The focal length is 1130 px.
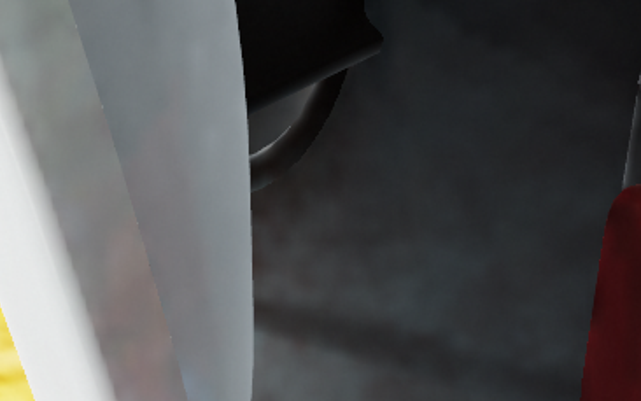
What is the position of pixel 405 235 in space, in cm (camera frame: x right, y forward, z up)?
(1.5, 19.7, -0.6)

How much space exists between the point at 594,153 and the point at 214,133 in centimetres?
8.3

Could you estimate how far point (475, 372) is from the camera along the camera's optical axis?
0.196 m

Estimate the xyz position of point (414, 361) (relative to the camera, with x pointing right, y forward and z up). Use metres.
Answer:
(0.017, 0.209, -0.030)

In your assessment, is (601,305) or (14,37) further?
(601,305)

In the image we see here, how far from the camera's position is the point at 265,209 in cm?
23.3

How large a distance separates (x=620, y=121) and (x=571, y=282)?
0.031 metres

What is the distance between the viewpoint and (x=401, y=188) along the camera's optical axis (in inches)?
7.53

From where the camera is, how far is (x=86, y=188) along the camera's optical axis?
0.129 ft

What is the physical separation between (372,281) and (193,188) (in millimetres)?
141

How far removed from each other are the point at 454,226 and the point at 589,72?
1.77 inches

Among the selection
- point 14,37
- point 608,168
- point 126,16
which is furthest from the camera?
point 608,168

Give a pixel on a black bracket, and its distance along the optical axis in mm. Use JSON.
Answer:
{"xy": [307, 35], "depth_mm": 174}

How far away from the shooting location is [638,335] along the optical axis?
0.080 m

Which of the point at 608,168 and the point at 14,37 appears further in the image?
the point at 608,168

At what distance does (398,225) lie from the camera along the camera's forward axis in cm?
19.7

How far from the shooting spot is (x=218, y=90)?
8.5 centimetres

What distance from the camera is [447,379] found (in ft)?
0.664
